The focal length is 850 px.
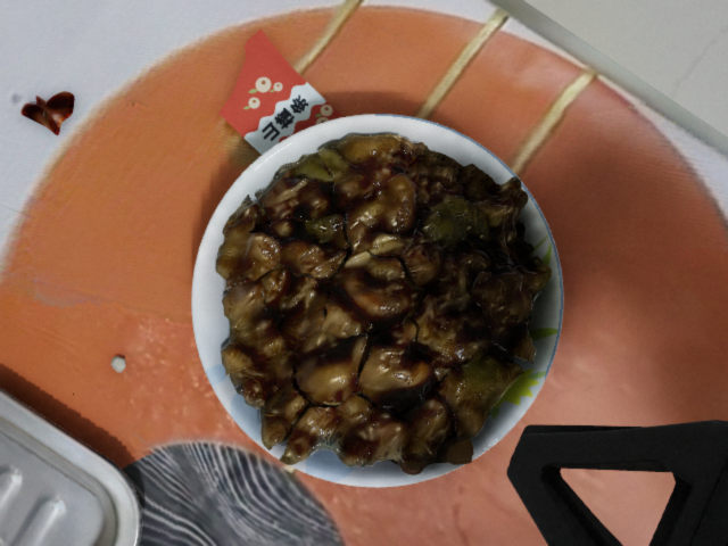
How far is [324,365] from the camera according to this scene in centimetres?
39.1

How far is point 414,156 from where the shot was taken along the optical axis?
42.4 cm

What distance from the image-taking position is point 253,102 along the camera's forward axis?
0.48 m

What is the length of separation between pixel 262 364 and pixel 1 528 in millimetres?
191

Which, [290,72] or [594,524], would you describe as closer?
[594,524]

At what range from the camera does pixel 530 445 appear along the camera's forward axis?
26.5cm

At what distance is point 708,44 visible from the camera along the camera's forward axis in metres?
1.00

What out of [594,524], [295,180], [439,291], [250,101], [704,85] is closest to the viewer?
[594,524]

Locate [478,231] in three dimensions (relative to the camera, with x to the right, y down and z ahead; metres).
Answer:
(0.055, -0.020, 0.407)

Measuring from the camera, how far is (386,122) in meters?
0.42

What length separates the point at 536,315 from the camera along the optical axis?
40.9cm

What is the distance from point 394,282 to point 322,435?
7.8 cm

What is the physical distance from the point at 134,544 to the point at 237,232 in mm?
172

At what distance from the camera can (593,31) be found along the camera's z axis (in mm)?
1017

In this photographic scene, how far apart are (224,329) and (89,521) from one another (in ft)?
0.47

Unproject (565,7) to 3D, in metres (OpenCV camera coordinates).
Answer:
(0.243, -0.319, 1.024)

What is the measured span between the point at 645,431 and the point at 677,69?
873 mm

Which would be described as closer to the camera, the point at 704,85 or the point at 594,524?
the point at 594,524

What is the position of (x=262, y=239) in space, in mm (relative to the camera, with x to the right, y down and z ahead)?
(-49, -16, 406)

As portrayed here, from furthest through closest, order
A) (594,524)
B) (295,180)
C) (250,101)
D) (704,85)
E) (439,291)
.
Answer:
(704,85) > (250,101) > (295,180) > (439,291) > (594,524)

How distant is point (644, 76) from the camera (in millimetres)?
1004
